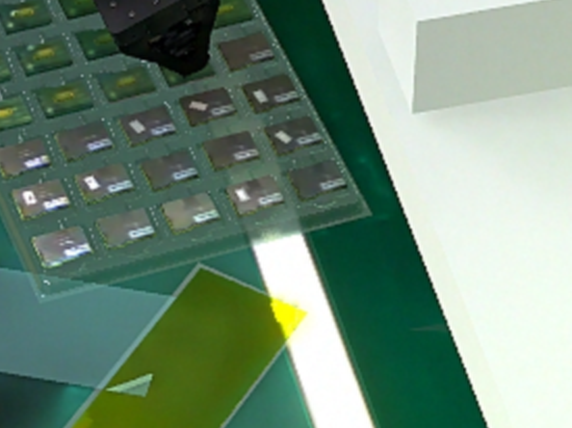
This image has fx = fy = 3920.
So how far away from us is the clear plastic strip at x=94, y=350 in this picture?
Options: 4.26m | 2.27m

2.27m

Which is farther out, the clear plastic module tray at x=317, y=217 or pixel x=508, y=283?
Options: pixel x=508, y=283 | the clear plastic module tray at x=317, y=217

the clear plastic module tray at x=317, y=217

How far is the clear plastic module tray at x=317, y=217 from the circuit module at x=127, y=88?
Options: 0.16m | 0.04m | 0.08m | 0.02m

0.16m

What distance is there between pixel x=84, y=194 and the clear plastic strip at x=94, y=350?
Options: 0.22m | 0.12m

0.12m

Compute the depth of the circuit module at x=127, y=88 in camera coordinates.
Options: 3.46m | 2.40m

2.40m

